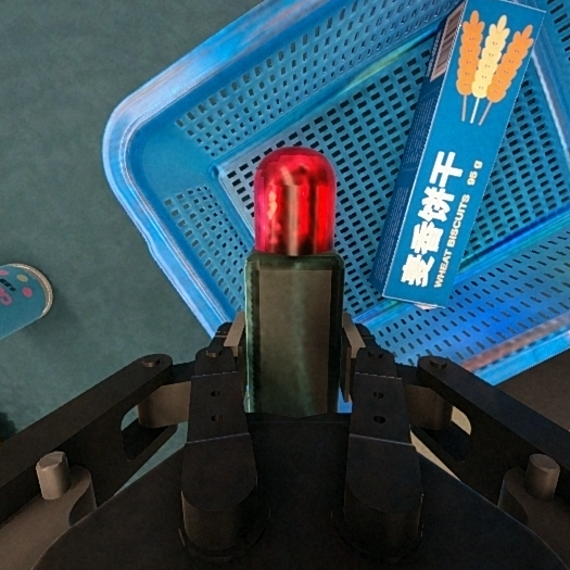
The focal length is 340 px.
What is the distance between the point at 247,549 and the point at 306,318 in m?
0.075

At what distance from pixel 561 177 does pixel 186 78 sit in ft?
1.010

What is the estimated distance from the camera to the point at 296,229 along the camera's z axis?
11.5 centimetres

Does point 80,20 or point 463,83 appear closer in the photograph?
point 463,83

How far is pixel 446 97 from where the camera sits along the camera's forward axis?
0.227 metres

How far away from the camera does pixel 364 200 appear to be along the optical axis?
0.964 feet

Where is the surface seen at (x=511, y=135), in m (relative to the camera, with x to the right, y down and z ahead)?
(0.190, -0.126, 0.280)

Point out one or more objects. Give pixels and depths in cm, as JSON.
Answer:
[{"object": "red-tipped container", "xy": [305, 318], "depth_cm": 12.1}, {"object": "biscuit box", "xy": [469, 96], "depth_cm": 22.7}, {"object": "blue basket", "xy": [142, 140], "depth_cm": 18.9}]

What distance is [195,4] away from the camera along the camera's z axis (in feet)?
0.827

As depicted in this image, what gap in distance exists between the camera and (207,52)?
0.172 meters

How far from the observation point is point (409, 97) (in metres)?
0.271

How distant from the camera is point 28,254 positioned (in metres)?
0.305

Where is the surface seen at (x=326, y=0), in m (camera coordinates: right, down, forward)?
(0.021, -0.142, 0.166)

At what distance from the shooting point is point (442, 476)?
6.7 cm

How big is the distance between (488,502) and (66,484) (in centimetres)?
8.1

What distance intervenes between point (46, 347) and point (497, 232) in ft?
1.416

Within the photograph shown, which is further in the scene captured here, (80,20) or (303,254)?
(80,20)

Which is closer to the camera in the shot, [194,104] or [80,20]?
[194,104]
